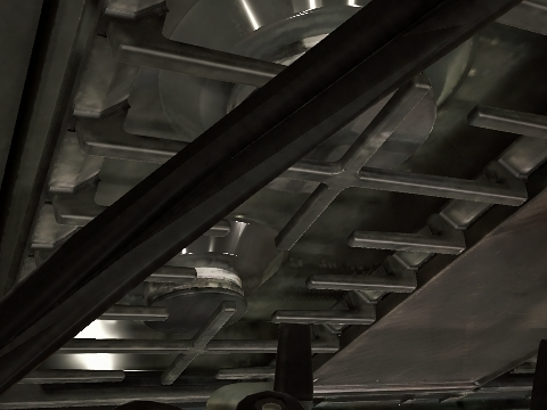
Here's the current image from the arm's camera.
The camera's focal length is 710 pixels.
1. Is the point at (3,378) nearer to the point the photo was taken from than the point at (31,103)?
yes
2. distance camera the point at (490,40)
In meters, please. Number only.
0.384
3. Measured from the camera, is the point at (259,185) farther than the point at (488,189)?
no
